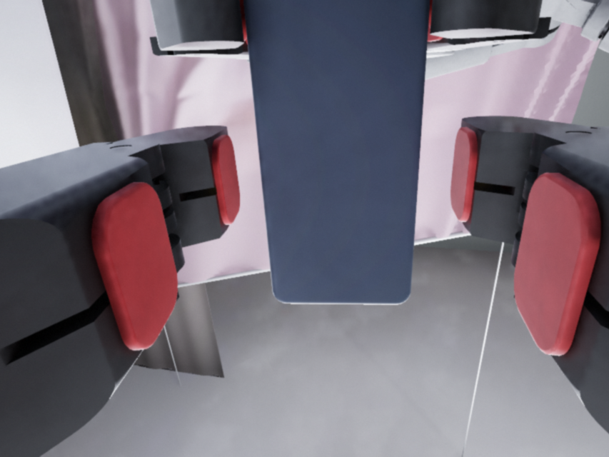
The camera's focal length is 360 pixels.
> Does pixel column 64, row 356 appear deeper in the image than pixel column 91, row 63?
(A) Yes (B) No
(B) No
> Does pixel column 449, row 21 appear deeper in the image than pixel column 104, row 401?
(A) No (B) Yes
(B) Yes
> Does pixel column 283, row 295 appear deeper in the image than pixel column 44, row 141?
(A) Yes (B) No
(B) No
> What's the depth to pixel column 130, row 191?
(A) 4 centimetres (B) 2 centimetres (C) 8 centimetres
(C) 8 centimetres
